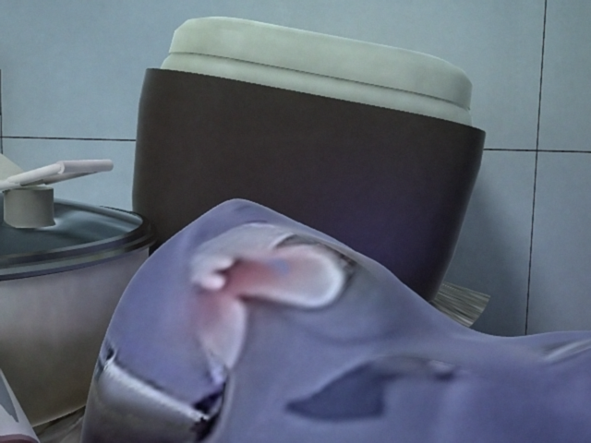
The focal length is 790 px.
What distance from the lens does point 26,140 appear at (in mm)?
928

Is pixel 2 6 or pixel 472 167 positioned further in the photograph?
pixel 2 6

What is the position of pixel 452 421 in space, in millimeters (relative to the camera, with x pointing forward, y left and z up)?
(397, -79, -100)

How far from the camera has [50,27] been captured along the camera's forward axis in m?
0.908

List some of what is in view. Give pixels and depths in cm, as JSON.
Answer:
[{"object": "cookware", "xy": [37, 215], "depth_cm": 50.6}]

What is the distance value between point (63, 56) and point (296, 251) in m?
0.572

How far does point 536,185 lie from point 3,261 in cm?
59.4

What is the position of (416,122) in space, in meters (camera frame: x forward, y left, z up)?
(0.618, -0.095, 0.078)

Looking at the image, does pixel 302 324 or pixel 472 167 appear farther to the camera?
pixel 472 167

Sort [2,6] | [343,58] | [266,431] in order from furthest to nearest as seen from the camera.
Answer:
[2,6] → [343,58] → [266,431]

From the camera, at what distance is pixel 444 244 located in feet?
2.164

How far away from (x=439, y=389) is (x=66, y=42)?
673 millimetres

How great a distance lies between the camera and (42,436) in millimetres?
504

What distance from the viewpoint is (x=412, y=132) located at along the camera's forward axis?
618 mm

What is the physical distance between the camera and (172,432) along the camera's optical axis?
1.250 ft

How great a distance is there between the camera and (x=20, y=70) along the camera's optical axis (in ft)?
3.014

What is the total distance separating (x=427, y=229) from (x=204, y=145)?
0.191m

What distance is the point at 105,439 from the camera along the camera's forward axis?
37.9 cm
